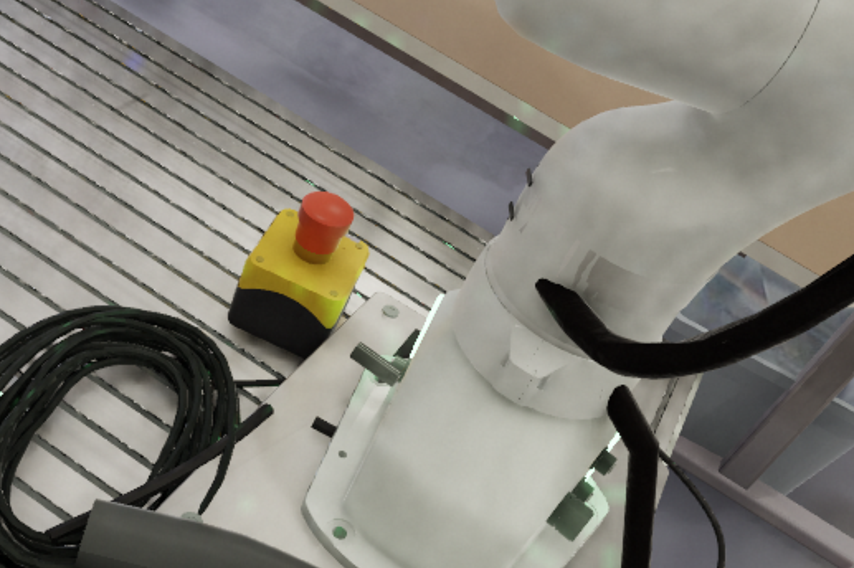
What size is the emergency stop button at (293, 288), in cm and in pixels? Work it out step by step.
Actual size ≈ 11.5 cm
Edges: (269, 341), (336, 195)
Apparent size = √((336 − 269)² + (341 − 195)²) = 161 px
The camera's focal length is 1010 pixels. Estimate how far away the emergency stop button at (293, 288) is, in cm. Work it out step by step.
Depth = focal length × actual size / apparent size = 1010 × 11.5 / 161 = 72.1 cm
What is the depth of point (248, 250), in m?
0.790
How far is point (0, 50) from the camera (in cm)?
86.9
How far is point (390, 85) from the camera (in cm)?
262.7
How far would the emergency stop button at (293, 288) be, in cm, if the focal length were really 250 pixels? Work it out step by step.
Depth = focal length × actual size / apparent size = 250 × 11.5 / 161 = 17.9 cm
